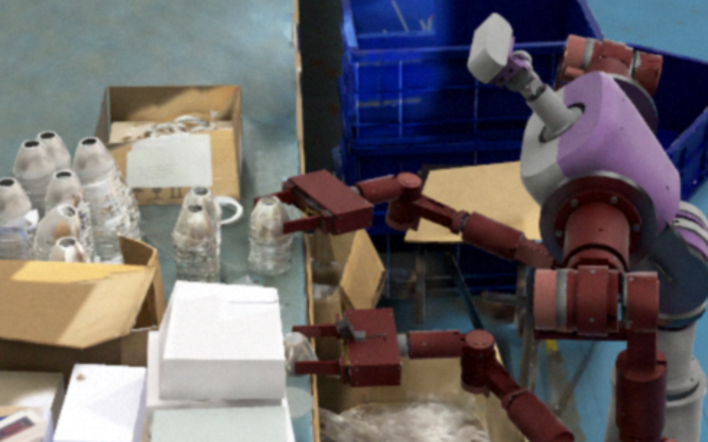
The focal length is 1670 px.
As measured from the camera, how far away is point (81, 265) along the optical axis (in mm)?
2681

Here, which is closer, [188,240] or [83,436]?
[83,436]

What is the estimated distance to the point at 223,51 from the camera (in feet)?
12.51

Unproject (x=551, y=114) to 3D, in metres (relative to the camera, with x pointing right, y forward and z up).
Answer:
(0.306, 2.600, 0.165)

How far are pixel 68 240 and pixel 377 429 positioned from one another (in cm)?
110.0

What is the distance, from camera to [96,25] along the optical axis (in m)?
3.94

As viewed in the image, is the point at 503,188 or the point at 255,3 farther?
the point at 255,3

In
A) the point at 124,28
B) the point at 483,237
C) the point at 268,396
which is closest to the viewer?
the point at 268,396

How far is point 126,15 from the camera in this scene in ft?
13.08

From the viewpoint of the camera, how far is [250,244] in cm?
301.2

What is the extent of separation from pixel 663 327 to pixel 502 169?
1160 mm

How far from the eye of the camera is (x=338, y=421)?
3510 millimetres

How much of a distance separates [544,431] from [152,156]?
97.4 centimetres

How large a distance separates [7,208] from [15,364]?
14.74 inches

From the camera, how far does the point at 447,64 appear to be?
3.92 metres

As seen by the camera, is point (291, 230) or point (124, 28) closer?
point (291, 230)

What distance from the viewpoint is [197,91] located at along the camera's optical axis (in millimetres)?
3318

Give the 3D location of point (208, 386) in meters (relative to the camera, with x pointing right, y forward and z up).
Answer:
(-0.202, 2.321, -0.230)

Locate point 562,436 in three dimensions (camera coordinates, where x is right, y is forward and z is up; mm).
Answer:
(327, 2624, -339)

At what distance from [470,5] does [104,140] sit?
1.29m

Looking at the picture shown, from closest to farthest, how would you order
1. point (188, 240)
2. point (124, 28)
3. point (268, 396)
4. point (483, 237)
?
1. point (268, 396)
2. point (188, 240)
3. point (483, 237)
4. point (124, 28)

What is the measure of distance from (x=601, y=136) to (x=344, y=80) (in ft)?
5.92

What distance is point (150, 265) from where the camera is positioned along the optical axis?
8.816 ft
